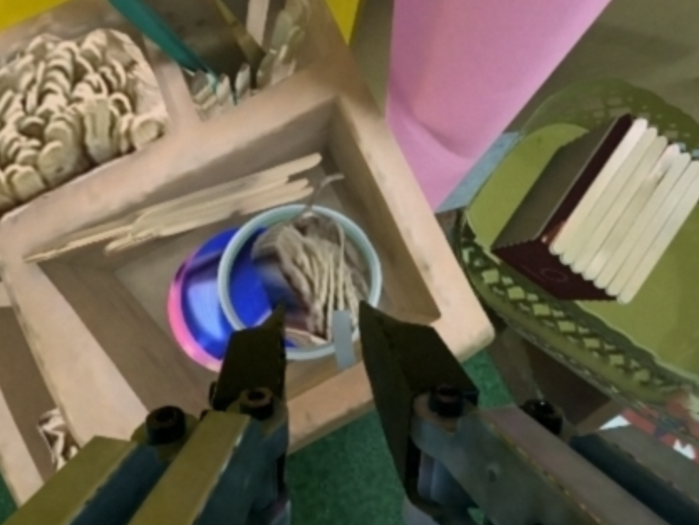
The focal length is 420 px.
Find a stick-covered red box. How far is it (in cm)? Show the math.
Position in the image: (587, 242)
Opposite edges: (543, 169), (663, 252)
Size in pixels = √((663 − 543)² + (252 − 169)²) = 146 px
Actual size ≈ 10.6 cm
Distance = focal length × actual size / size in pixels = 420 × 10.6 / 146 = 30.5 cm
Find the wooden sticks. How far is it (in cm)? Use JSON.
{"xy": [168, 217], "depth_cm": 18.6}
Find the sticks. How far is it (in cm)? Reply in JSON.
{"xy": [287, 52], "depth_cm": 17.6}
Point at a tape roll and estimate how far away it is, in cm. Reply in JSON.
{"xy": [279, 212], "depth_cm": 23.0}
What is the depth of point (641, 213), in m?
0.282
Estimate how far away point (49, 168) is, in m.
0.156
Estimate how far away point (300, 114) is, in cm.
16.6
